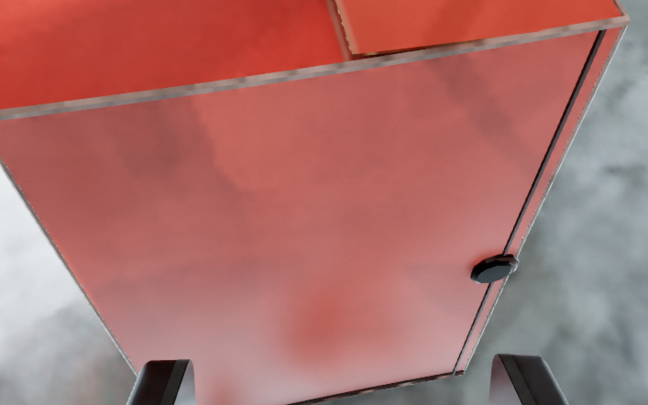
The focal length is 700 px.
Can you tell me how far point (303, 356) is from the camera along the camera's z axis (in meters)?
0.213

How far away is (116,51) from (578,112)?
8.8 cm

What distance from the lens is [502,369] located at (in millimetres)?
100

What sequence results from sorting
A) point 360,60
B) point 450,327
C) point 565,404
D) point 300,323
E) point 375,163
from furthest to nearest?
1. point 450,327
2. point 300,323
3. point 375,163
4. point 360,60
5. point 565,404

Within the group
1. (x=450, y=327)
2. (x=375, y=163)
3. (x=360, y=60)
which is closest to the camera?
(x=360, y=60)

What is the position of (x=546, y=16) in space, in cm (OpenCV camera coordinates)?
(3.8, -3.1, 11.9)

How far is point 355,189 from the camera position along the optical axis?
0.142 m

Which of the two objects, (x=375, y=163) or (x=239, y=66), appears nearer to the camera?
(x=239, y=66)

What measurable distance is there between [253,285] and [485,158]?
62mm

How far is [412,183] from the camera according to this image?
145mm

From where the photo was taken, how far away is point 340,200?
0.474 ft

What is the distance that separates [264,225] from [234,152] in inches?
0.99

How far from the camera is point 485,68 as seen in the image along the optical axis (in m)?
0.121

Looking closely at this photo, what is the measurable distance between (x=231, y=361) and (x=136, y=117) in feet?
0.355

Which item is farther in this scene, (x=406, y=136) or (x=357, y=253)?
(x=357, y=253)

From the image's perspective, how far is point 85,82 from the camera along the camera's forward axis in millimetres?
112

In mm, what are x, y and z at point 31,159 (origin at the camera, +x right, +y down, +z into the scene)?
(-49, -7, 118)

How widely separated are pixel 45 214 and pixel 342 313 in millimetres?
89

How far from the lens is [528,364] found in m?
0.100

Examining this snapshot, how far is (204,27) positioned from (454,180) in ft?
0.201

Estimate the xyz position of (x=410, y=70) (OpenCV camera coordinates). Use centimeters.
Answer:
(1.5, -2.2, 11.8)

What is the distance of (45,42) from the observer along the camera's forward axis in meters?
0.117
